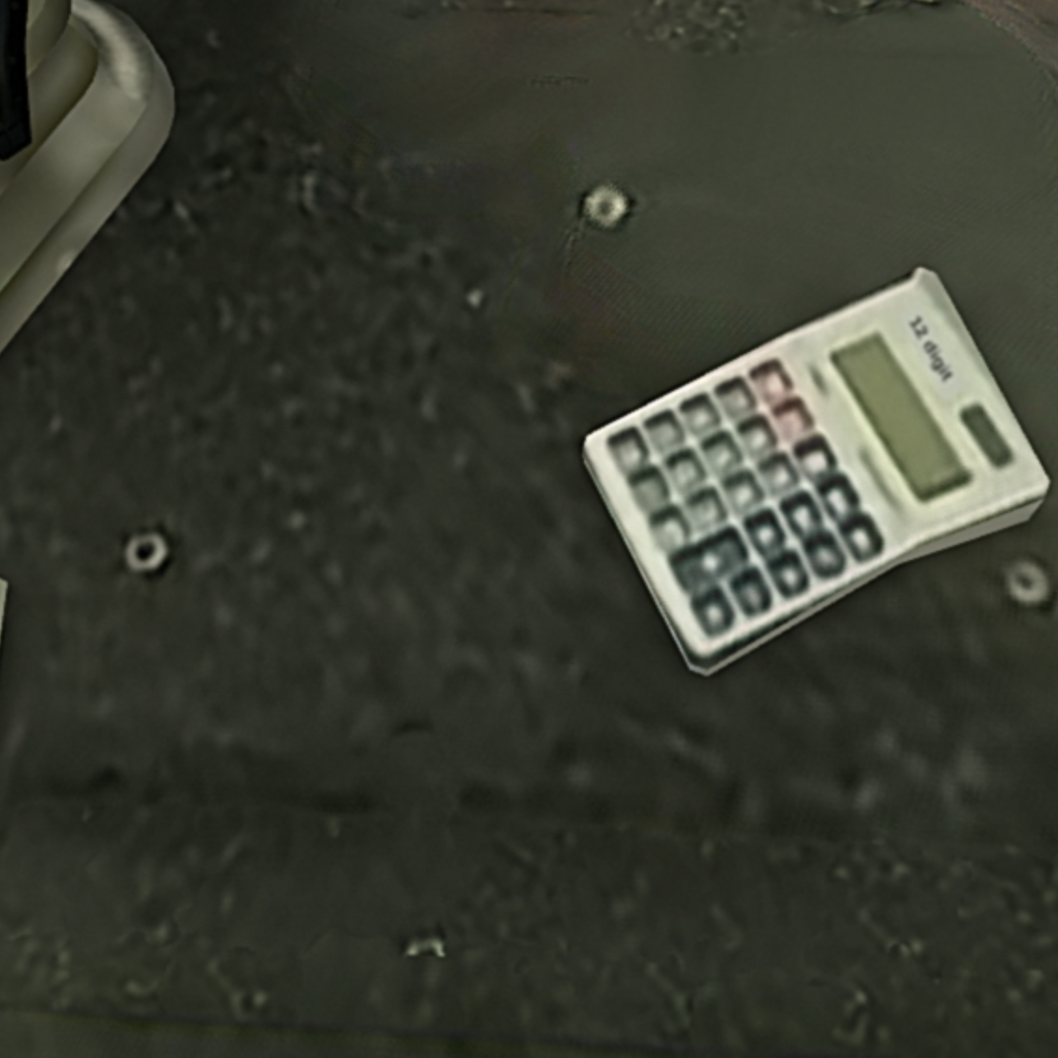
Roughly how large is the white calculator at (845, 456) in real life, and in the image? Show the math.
True span ≈ 13.4 cm
Edges: (636, 561), (996, 382)
Span in pixels = sqrt((996 - 636)^2 + (561 - 382)^2) = 402 px
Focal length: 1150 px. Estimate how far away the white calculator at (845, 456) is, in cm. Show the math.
Depth = focal length * true span / span in pixels = 1150 * 13.4 / 402 = 38.3 cm
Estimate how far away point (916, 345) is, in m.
0.392
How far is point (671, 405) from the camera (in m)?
0.395
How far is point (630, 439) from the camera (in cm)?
39.2
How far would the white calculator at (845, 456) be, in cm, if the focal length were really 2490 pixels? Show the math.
Depth = focal length * true span / span in pixels = 2490 * 13.4 / 402 = 83.0 cm
